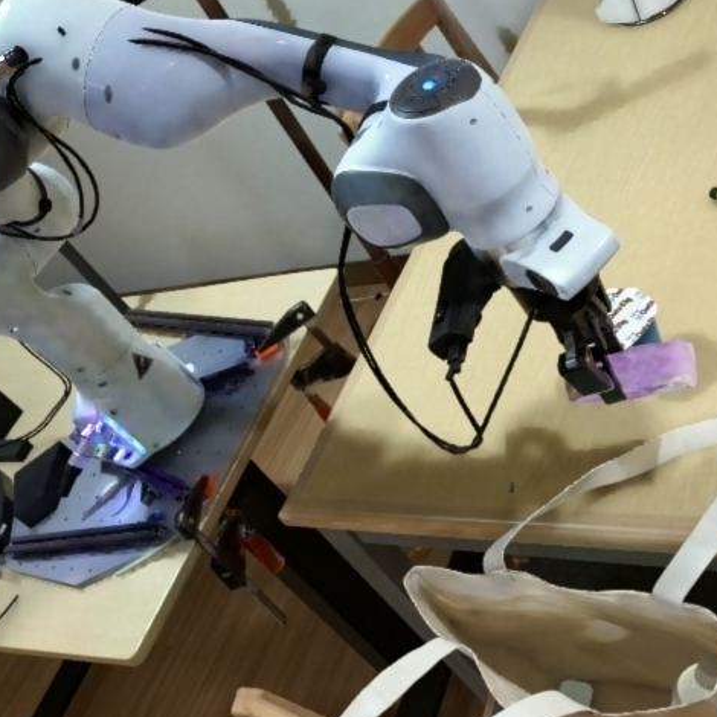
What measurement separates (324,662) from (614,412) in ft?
3.962

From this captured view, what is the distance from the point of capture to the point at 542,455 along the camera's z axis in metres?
1.079

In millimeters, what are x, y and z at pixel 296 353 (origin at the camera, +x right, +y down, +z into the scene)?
(-92, -7, 1446)

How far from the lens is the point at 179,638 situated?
2.336 metres

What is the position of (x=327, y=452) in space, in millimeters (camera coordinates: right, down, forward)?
(-42, 127, 1282)

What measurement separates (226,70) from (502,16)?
1415 mm

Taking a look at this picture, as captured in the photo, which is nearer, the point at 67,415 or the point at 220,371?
the point at 220,371

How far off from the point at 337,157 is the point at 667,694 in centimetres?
181.1

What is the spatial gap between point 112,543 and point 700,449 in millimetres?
786

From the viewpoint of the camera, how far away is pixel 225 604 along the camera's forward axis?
233.4 cm

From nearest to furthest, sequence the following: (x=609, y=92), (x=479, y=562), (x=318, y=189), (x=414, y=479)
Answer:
1. (x=414, y=479)
2. (x=609, y=92)
3. (x=479, y=562)
4. (x=318, y=189)

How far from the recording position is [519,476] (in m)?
1.075

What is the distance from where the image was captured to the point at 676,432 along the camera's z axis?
3.211 ft

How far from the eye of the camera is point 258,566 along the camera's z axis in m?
2.366

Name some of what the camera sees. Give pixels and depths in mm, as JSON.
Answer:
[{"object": "purple packet", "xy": [641, 376], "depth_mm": 880}]

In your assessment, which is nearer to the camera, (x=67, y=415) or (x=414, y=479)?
(x=414, y=479)

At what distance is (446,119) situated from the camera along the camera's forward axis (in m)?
0.691

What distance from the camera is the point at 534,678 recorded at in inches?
46.60
